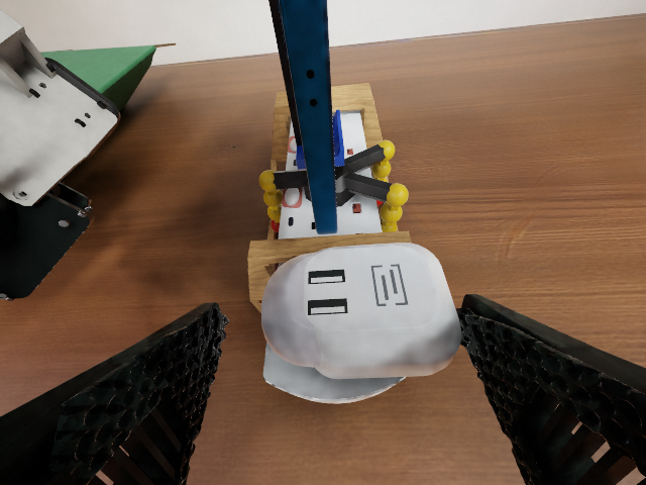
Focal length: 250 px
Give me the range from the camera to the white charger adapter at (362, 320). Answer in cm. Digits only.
7.9
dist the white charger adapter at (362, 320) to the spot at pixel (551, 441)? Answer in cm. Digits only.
5.4
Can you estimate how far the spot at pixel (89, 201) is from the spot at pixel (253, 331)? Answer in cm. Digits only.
14.8
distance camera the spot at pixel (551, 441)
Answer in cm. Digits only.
6.3
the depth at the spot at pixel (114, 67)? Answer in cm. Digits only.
28.4
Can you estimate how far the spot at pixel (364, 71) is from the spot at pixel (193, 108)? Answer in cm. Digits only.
26.4
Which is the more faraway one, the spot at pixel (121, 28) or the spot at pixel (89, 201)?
spot at pixel (121, 28)
